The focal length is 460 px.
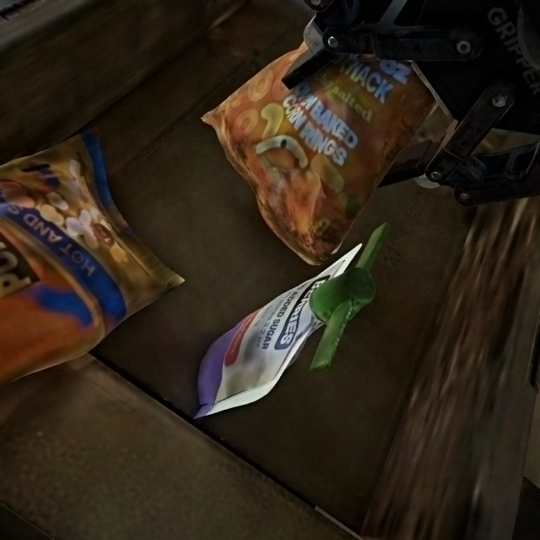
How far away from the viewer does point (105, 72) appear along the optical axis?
0.950 feet

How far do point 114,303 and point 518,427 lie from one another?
0.20 metres

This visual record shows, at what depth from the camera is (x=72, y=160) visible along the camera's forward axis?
0.816ft

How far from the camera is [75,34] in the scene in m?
0.25

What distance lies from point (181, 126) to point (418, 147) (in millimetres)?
167

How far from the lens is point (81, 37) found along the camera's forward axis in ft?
0.84

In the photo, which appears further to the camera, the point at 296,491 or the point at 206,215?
the point at 206,215

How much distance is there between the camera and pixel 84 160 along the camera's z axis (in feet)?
0.83

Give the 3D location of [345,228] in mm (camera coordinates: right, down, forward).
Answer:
(40, -22, 244)

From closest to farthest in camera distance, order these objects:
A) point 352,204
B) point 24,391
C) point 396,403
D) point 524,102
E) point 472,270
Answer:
point 524,102
point 24,391
point 352,204
point 396,403
point 472,270

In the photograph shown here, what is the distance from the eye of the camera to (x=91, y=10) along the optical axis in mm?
251

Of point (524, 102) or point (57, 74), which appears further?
point (57, 74)

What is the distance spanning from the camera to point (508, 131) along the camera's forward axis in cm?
44.9

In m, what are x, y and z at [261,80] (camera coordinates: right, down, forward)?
(-0.005, -0.112, 0.272)

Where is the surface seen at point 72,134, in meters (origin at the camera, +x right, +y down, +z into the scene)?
(-0.127, -0.087, 0.293)

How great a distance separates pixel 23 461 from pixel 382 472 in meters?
0.18

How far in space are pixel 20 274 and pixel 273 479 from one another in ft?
0.53

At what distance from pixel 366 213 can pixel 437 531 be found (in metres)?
0.22

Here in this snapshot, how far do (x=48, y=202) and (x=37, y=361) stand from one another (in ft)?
0.23

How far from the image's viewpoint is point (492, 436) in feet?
0.68

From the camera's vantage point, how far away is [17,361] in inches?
7.11

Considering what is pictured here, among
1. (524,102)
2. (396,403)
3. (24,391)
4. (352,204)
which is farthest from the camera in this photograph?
(396,403)
